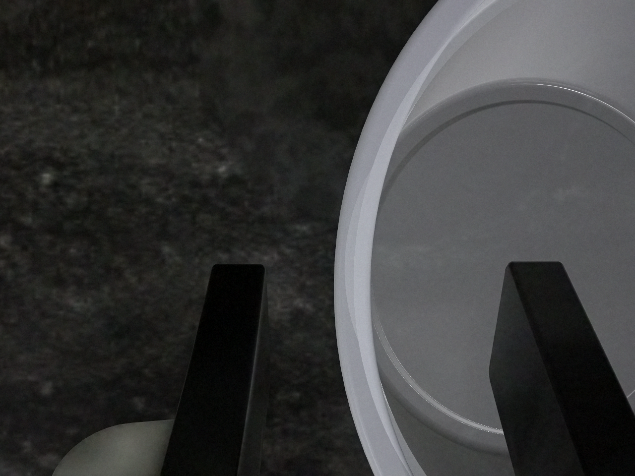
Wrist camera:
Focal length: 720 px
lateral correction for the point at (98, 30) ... Left.
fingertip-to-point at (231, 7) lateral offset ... 0.029 m left.
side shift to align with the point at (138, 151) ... 0.050 m left.
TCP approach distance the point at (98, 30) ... 0.082 m.
